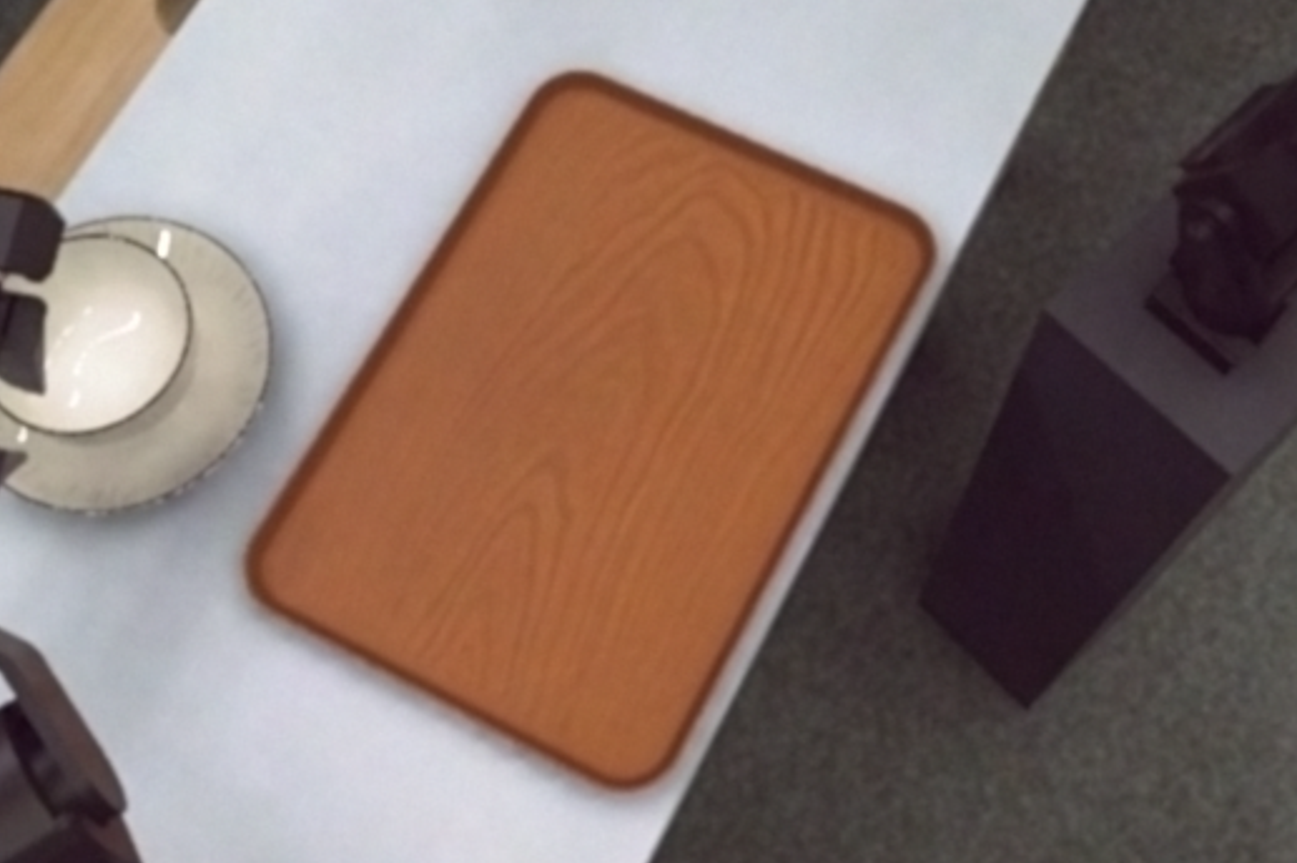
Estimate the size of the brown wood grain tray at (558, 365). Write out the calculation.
Physical size ≈ 37.6 cm
Opposite edges: (437, 702), (735, 133)
Size in the image = √((735 - 437)² + (702 - 133)²) = 642 px
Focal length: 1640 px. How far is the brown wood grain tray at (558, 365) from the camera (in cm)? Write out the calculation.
Distance = focal length × physical size / size in the image = 1640 × 37.6 / 642 = 96.0 cm
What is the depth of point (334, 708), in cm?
86.9
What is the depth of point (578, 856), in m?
0.837
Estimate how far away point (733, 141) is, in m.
0.966
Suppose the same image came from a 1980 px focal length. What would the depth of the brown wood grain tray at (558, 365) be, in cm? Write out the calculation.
Distance = focal length × physical size / size in the image = 1980 × 37.6 / 642 = 116.0 cm
